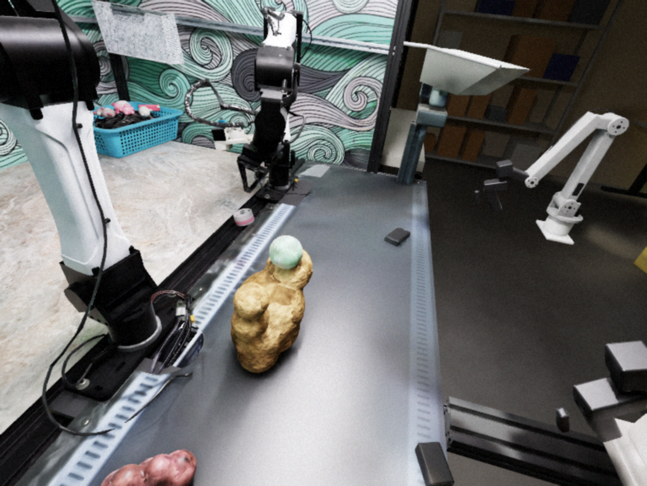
(1) What's the depth to the lumpy brown figurine seen at (259, 307)?
Solution: The depth is 37.9 centimeters.
(2) quick q: the teal plastic basket seen at (117, 153) under 43 centimeters from the cam? Write 1 for yes and 0 for no.
Solution: 0
(3) From the camera, how far is the small dark grey block seen at (396, 236)?
Solution: Close to 79.8 centimeters.
(4) Between pixel (503, 386) and pixel (384, 226), which is at greater depth?
Solution: Pixel (503, 386).
(5) For this image, determine the depth of pixel (483, 74).
Solution: Maybe 82.7 centimeters.
(6) Along the viewing direction, how far away is pixel (285, 263)?
Solution: About 42.1 centimeters from the camera.
(7) how much deeper in the frame is pixel (316, 129) than pixel (590, 394)
Solution: Around 86.3 centimeters, I think.
